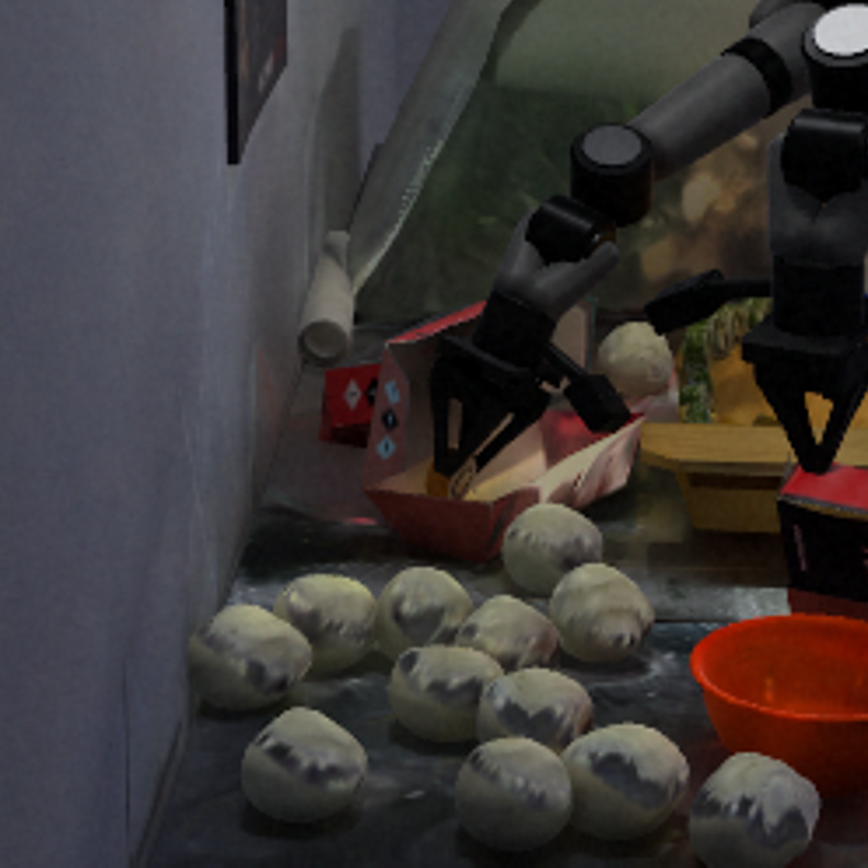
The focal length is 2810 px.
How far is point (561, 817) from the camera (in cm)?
164.2
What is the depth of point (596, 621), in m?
1.898
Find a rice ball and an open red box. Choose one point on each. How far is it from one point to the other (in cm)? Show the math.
Rice ball: at (568, 544), depth ~ 202.0 cm
Open red box: at (841, 561), depth ~ 186.8 cm
Difference across the image ~ 18.1 cm
Depth difference = 202.0 - 186.8 = 15.2 cm
Total distance = sqrt(difference across the image**2 + depth difference**2) = sqrt(18.1**2 + 15.2**2) = 23.6 cm
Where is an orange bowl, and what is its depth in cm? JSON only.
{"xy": [841, 694], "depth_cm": 181.1}
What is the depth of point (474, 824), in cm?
163.8
